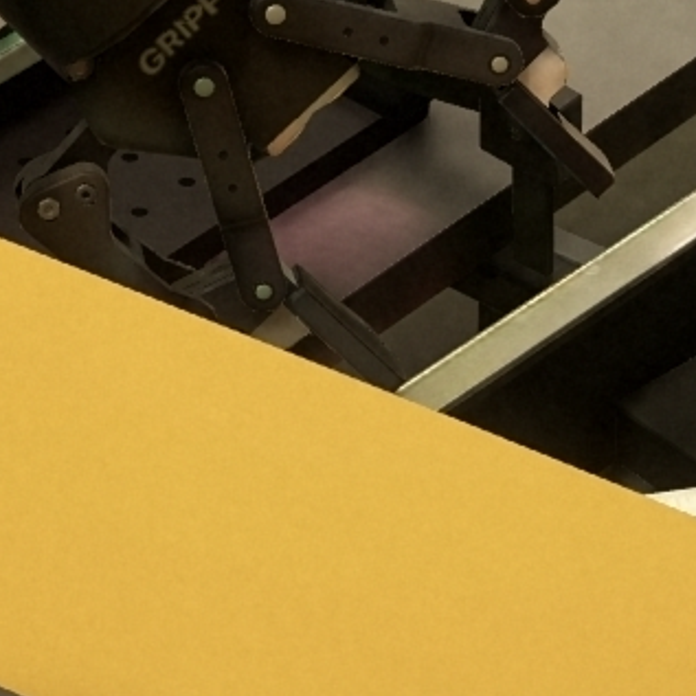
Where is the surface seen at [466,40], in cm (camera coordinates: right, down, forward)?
(2.9, -7.5, 126.7)

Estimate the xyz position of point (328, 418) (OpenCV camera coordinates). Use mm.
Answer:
(-3, 10, 753)

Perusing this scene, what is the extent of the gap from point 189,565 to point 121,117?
55.3cm

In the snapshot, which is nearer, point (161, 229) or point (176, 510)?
point (176, 510)

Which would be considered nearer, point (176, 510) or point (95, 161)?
point (176, 510)

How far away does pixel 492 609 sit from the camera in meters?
0.71

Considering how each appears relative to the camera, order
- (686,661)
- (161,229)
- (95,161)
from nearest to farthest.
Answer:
(686,661)
(95,161)
(161,229)

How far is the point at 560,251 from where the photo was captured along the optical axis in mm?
3123

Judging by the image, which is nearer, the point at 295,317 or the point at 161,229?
the point at 295,317

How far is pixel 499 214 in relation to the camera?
180.5cm

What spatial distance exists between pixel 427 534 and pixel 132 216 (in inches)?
40.74

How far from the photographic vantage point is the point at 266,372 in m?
0.76

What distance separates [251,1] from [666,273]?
0.29 meters

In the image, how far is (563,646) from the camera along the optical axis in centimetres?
70.9

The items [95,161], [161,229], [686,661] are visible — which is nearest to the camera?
[686,661]

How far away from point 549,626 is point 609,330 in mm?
817

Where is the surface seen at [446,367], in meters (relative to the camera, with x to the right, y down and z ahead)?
(0.028, 0.006, 1.465)

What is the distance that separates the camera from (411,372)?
3.05 metres

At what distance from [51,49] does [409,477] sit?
1.722 feet

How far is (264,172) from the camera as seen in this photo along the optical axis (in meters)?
1.78

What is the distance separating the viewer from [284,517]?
0.73 meters

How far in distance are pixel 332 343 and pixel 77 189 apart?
7.6 centimetres

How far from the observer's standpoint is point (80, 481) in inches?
29.07
